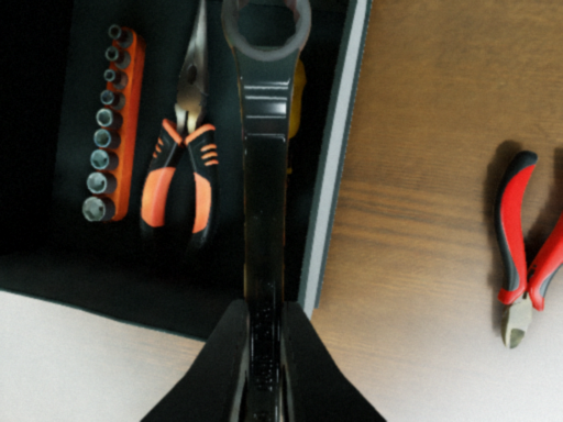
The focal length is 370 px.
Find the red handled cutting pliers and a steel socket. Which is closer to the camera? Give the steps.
Red handled cutting pliers: pixel (522, 287), depth ≈ 20.2 cm
Steel socket: pixel (96, 211), depth ≈ 23.5 cm
Compare the depths: 20.2 < 23.5
Answer: red handled cutting pliers
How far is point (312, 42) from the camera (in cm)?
22.2
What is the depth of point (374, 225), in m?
0.23
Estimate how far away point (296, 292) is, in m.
0.23
